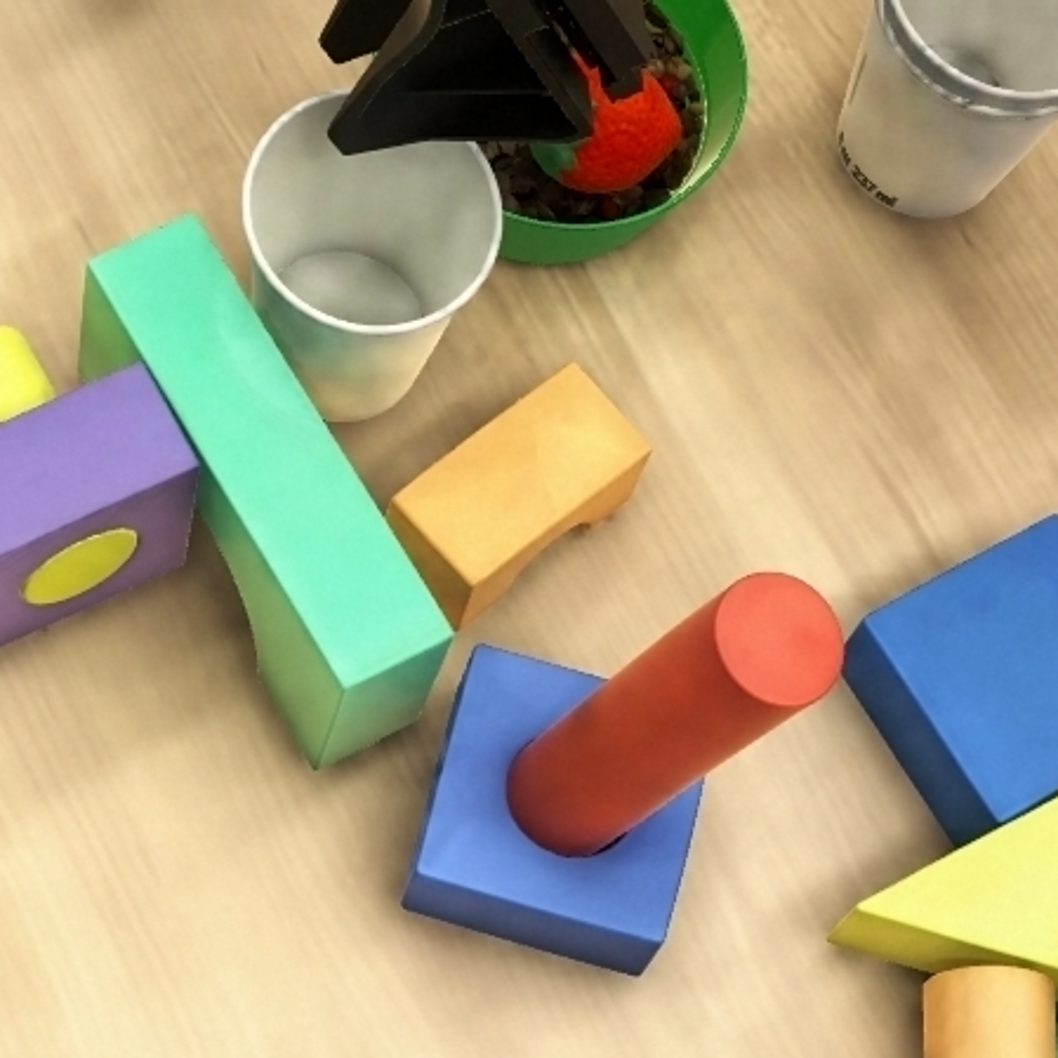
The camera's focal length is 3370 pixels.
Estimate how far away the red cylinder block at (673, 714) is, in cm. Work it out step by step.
Physical size ≈ 3.7 cm
Opposite edges: (634, 657), (711, 770)
Size in the image = sqrt((711 - 634)^2 + (770 - 657)^2) = 137 px
Distance from the camera = focal length * physical size / size in the image = 3370 * 3.7 / 137 = 91.0 cm
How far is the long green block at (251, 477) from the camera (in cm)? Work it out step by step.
Physical size ≈ 16.5 cm
Opposite edges: (116, 247), (400, 730)
Size in the image = sqrt((400 - 116)^2 + (730 - 247)^2) = 560 px
Distance from the camera = focal length * physical size / size in the image = 3370 * 16.5 / 560 = 99.3 cm
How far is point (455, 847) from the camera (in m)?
0.978
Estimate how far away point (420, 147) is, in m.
1.017
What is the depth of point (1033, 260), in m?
1.114
